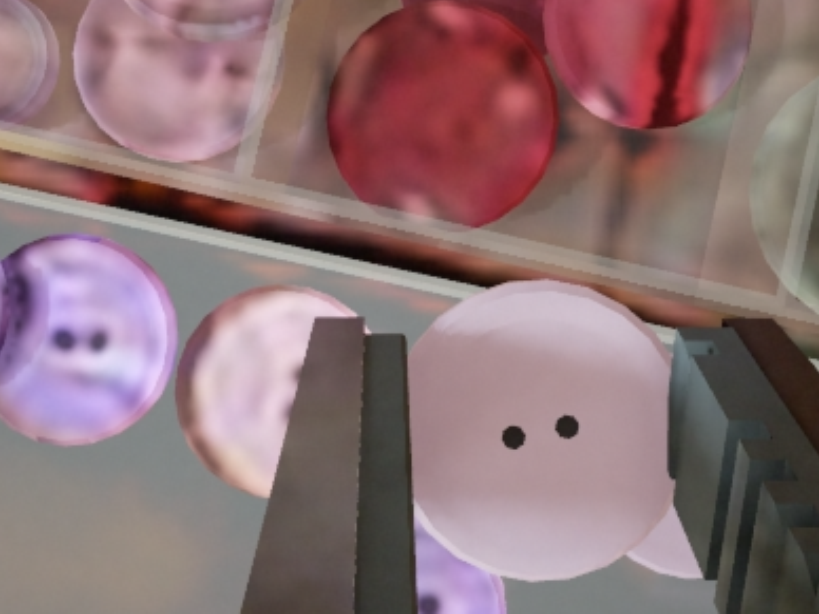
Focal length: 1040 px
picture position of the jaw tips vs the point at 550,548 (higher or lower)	higher
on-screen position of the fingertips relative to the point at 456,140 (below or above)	below
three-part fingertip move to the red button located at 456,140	left: 0.1 inches, up: 0.3 inches and forward: 1.7 inches
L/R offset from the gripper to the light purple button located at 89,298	left: 1.7 inches
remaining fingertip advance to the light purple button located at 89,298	1.5 inches
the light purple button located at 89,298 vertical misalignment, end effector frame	down: 0.4 inches
